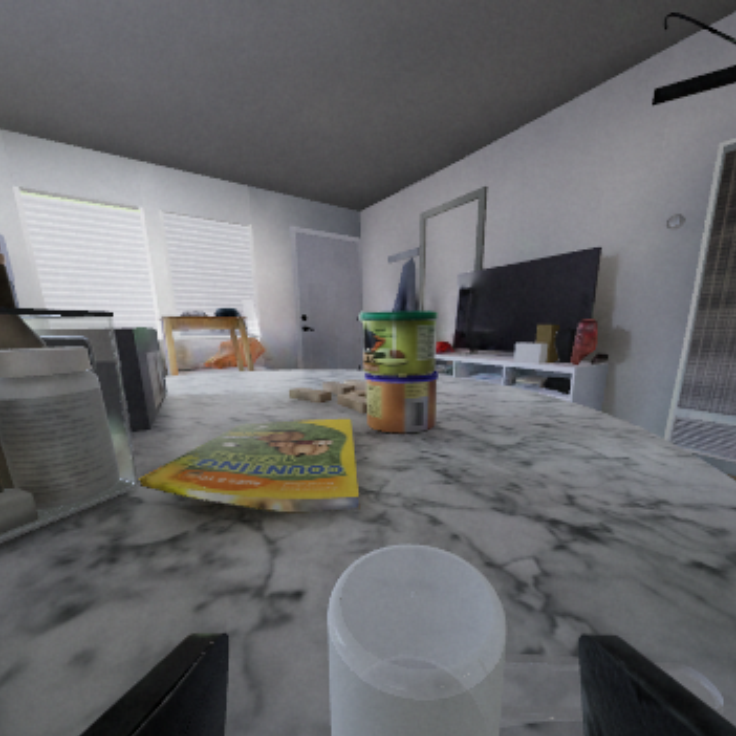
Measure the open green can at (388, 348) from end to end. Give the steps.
True size: about 8.0 cm
Edge pixels: (362, 348), (436, 348)
Apparent size = 436 - 362 = 74 px
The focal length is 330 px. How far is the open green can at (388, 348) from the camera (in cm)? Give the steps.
Distance from the camera = focal length * true size / apparent size = 330 * 8.0 / 74 = 35.7 cm
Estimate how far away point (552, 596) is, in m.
0.143
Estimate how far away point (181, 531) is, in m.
0.191
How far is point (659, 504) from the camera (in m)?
0.217
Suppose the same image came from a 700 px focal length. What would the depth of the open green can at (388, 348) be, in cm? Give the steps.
Distance from the camera = focal length * true size / apparent size = 700 * 8.0 / 74 = 75.7 cm
